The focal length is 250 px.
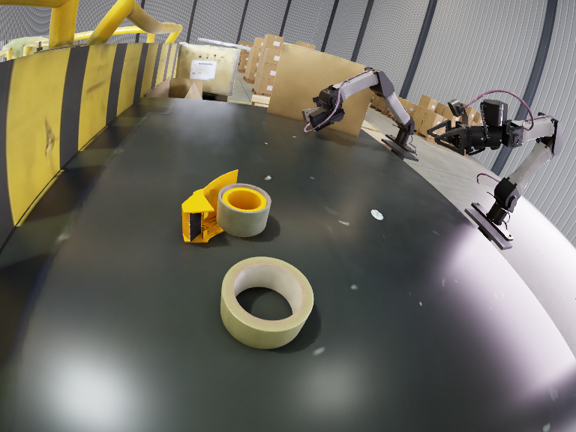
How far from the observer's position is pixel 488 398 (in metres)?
0.21

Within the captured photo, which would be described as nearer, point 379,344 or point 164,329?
point 164,329

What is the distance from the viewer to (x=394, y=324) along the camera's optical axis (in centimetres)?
31.2

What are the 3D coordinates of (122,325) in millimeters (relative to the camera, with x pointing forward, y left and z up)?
(220, 186, -123)

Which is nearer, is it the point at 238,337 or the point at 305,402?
the point at 305,402

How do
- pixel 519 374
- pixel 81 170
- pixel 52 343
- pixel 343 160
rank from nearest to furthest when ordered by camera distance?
pixel 52 343
pixel 519 374
pixel 81 170
pixel 343 160

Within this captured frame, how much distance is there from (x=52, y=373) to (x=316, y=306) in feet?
1.10

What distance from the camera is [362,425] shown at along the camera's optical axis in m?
0.19

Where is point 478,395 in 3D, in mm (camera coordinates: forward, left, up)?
(218, -274, -258)

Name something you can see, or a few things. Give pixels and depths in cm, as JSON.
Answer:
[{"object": "large cream box", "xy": [199, 67], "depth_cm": 169.7}, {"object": "beige tape roll", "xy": [257, 328], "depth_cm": 22.3}, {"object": "grey tape roll", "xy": [237, 220], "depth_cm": 36.5}, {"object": "yellow tape dispenser", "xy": [200, 224], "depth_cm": 35.7}]

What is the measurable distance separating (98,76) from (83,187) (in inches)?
15.38

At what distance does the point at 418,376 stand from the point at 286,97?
1.10 m

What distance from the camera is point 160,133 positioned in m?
0.65

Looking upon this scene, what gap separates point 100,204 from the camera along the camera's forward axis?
359mm

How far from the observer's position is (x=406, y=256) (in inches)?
17.62

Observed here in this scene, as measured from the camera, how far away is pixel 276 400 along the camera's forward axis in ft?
0.67

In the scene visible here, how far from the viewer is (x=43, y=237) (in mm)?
261

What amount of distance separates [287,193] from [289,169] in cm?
11.8
